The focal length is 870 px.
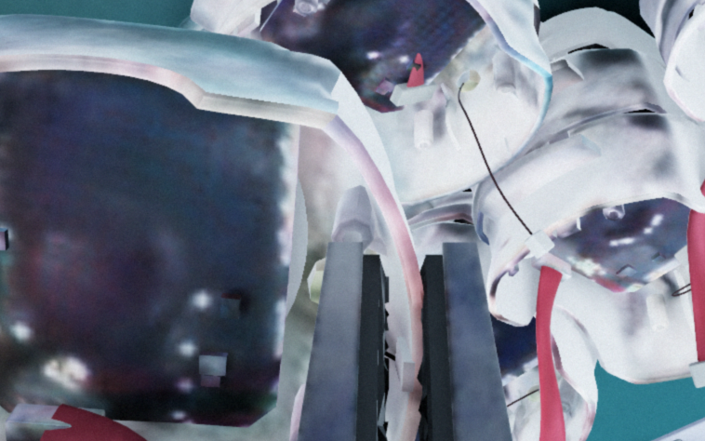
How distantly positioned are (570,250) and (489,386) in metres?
0.182

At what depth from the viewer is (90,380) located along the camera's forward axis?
5.23 inches

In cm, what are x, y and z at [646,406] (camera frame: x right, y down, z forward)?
(13.4, 8.5, 39.5)

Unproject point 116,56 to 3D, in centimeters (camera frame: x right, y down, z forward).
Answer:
(-2.8, -2.0, 10.4)

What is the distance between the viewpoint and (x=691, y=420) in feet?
1.301

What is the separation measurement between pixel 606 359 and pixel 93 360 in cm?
17.4

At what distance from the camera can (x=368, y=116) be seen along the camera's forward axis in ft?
0.383

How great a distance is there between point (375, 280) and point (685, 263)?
0.160 m

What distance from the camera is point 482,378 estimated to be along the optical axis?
8.6cm

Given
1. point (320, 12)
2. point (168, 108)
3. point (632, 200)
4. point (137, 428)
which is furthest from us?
point (320, 12)

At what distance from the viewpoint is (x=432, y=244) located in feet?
0.863

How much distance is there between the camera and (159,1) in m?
0.314

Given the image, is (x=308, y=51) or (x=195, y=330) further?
(x=308, y=51)

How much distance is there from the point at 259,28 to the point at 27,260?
13.3 cm

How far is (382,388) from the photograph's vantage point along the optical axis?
0.088 m

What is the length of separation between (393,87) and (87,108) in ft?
0.455

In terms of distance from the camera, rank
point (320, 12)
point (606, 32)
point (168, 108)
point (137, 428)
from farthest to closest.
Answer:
1. point (606, 32)
2. point (320, 12)
3. point (137, 428)
4. point (168, 108)

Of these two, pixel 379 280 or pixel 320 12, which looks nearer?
pixel 379 280

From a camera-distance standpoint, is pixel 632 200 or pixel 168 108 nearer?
pixel 168 108

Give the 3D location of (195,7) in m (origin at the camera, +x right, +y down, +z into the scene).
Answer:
(-0.040, -0.054, 0.220)

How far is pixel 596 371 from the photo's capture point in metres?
0.387

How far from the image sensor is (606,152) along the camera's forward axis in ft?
0.720

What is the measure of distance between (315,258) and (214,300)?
0.67 inches
